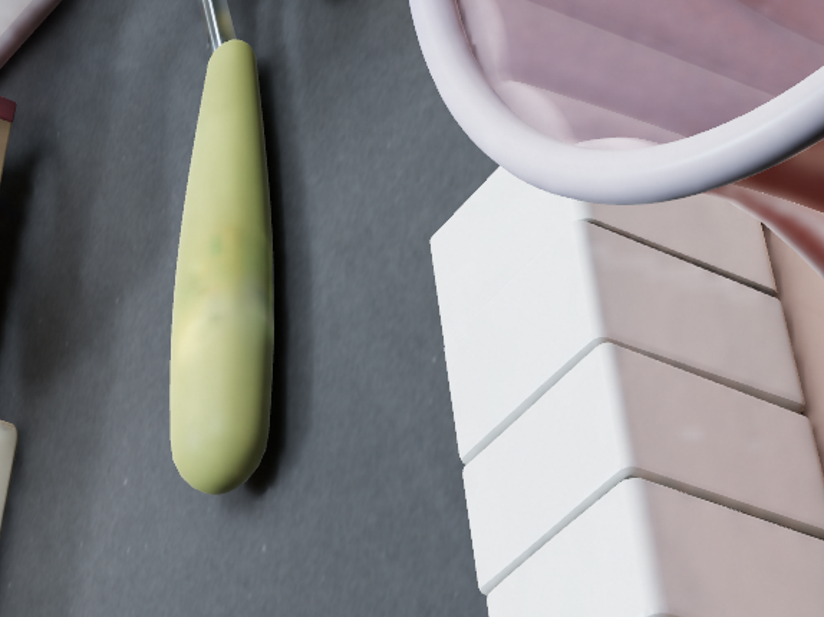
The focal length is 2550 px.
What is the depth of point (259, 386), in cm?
49.3
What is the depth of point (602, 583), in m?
0.330
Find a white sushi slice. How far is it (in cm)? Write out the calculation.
Pixel: (573, 451)
Edges: (463, 481), (812, 428)
Size in the image = √((812 − 463)² + (481 − 428)²) = 353 px
Physical size ≈ 5.0 cm
Depth = focal length × physical size ÷ size in the image = 2550 × 5.0 ÷ 353 = 36.1 cm
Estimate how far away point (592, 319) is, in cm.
34.6
